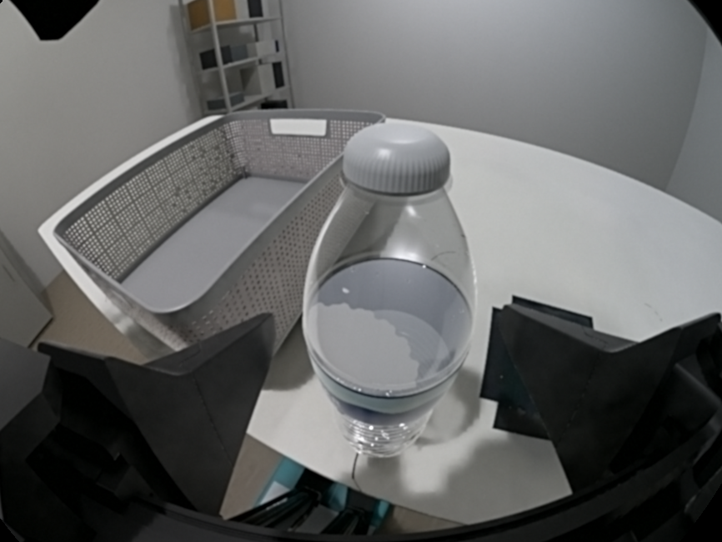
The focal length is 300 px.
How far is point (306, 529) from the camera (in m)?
0.567
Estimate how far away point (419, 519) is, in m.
0.661
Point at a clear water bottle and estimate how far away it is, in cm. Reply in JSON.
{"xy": [382, 366], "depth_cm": 8.0}
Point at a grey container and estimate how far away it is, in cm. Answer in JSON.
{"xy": [227, 279], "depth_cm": 15.6}
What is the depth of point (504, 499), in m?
0.144
